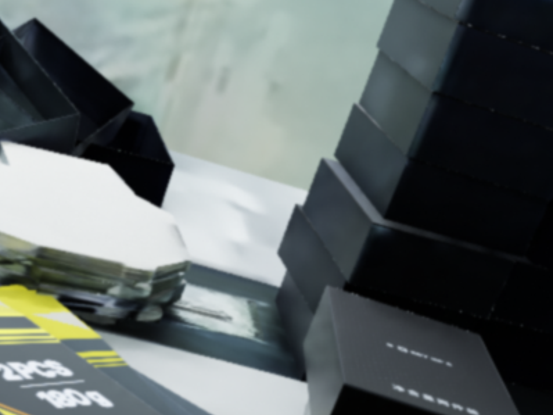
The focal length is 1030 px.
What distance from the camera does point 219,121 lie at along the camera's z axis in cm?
142.2

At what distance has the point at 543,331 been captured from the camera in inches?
34.65

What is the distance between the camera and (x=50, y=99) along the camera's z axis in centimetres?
107.9

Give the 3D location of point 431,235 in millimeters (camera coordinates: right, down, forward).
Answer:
(123, 23, 833)

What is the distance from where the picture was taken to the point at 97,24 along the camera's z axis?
53.41 inches

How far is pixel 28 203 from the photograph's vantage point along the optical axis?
0.864 metres

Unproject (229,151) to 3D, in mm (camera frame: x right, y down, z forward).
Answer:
(-66, -76, 1438)

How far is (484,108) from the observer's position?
807 millimetres

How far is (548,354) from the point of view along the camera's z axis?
89.2 cm

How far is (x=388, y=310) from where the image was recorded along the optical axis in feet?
2.611

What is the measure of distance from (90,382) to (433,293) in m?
0.308

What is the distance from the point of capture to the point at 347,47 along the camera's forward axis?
4.634 ft

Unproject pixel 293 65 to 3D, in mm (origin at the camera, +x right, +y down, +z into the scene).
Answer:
(21, -189, 1410)
